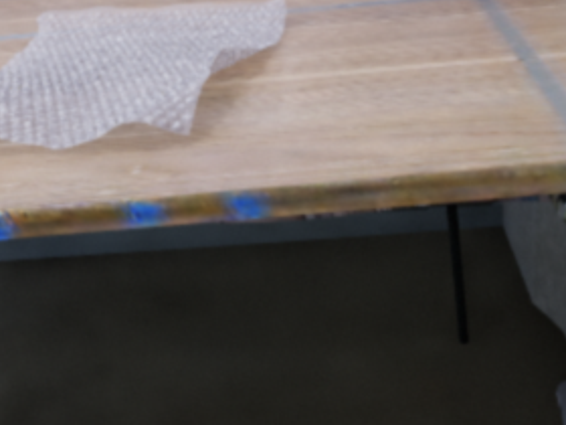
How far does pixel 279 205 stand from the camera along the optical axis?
47.5cm

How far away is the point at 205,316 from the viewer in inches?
71.46

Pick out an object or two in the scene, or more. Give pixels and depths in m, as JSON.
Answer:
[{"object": "bubble wrap sheet", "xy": [73, 67], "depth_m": 0.773}]

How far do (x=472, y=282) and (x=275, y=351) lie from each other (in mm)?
540

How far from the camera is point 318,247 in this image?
2023 mm

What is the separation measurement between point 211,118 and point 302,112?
3.00 inches

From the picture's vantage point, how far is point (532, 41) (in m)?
0.67

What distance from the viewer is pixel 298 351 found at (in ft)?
5.36

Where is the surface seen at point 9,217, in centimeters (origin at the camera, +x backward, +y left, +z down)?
(-50.0, 18.1, 0.5)

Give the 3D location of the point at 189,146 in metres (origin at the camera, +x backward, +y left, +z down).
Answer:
(-0.547, 0.068, -0.049)

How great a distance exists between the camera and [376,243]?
1.99m

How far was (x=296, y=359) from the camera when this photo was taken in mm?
1608

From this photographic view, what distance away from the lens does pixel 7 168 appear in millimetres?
556
